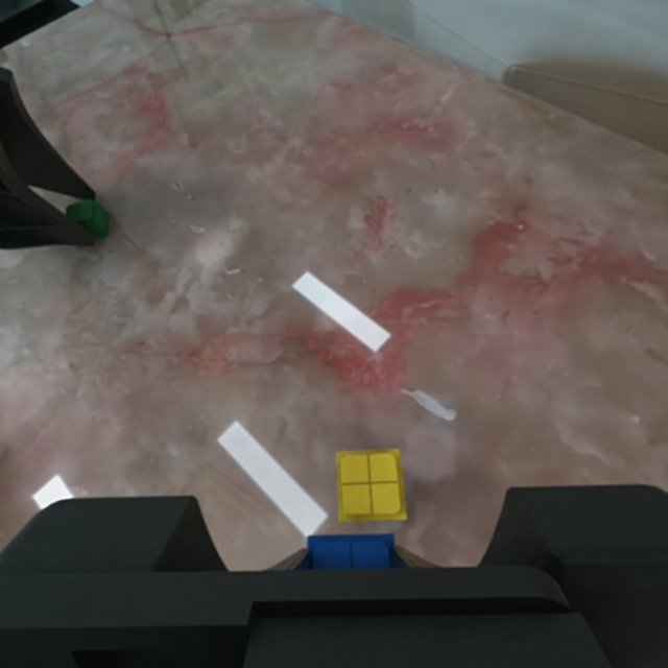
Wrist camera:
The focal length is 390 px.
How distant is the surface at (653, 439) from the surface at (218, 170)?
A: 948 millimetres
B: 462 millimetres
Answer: B
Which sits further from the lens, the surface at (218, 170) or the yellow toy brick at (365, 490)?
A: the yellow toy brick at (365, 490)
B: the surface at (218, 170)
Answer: B
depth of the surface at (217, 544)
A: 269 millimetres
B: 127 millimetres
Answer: A
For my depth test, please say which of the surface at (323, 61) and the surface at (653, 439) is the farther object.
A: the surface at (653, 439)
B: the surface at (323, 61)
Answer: B
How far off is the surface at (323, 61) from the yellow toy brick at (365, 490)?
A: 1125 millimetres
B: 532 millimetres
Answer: B
